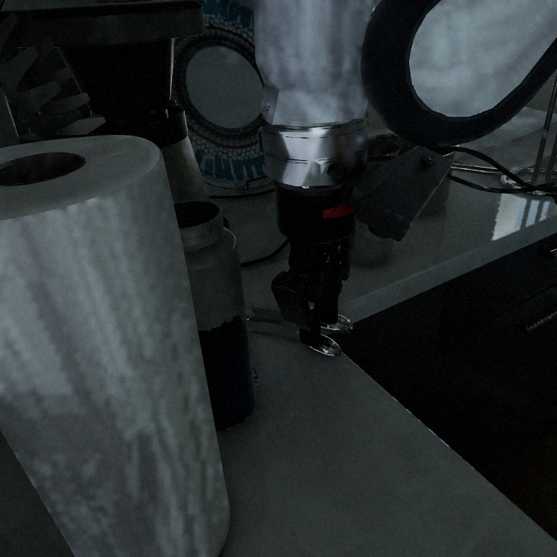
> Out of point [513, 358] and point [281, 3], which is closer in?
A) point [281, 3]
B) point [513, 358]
A)
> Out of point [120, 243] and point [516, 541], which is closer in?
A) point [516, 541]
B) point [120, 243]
B)
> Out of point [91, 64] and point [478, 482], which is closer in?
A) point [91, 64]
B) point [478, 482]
B)
